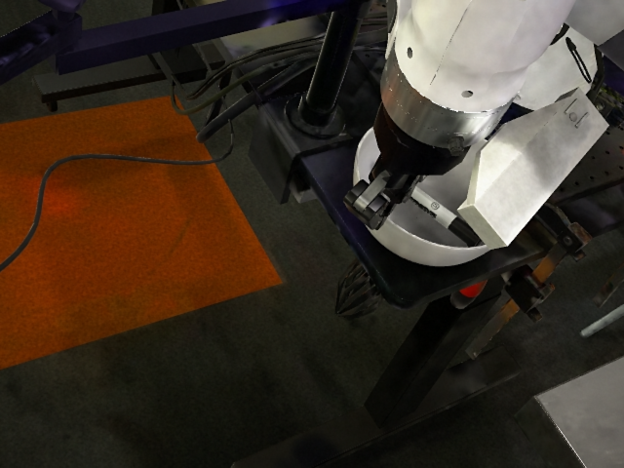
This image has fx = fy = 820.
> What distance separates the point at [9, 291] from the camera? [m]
1.64
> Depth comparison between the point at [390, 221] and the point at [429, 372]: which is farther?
point at [429, 372]
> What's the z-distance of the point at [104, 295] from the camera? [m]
1.69
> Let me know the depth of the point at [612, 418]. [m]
0.61
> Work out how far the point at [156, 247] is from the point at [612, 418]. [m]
1.32
